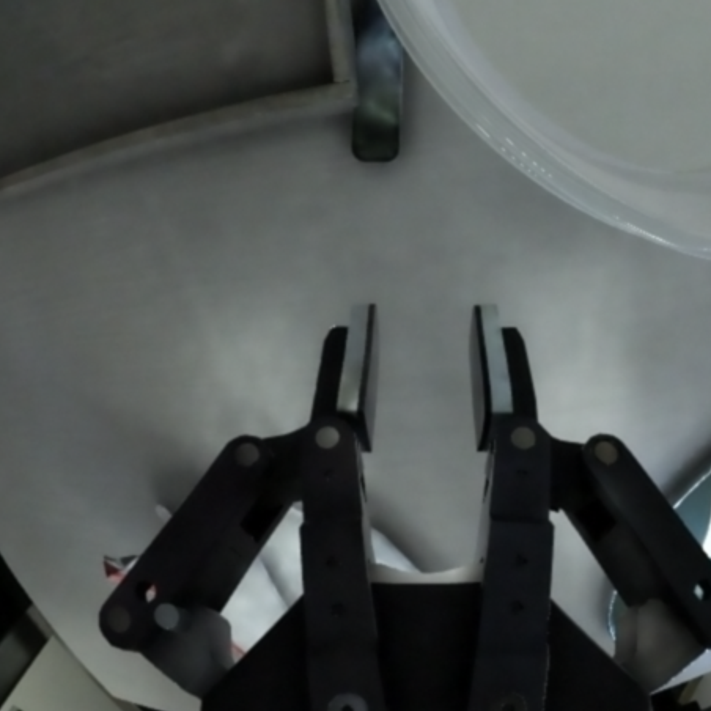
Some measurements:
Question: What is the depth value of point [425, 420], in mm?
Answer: 224 mm

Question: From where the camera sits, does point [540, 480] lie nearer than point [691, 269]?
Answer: yes

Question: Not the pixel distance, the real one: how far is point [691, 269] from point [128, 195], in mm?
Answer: 274 mm

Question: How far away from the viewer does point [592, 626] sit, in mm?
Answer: 276 mm

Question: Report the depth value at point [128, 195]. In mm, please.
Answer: 203 mm

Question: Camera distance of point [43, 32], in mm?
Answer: 172 mm

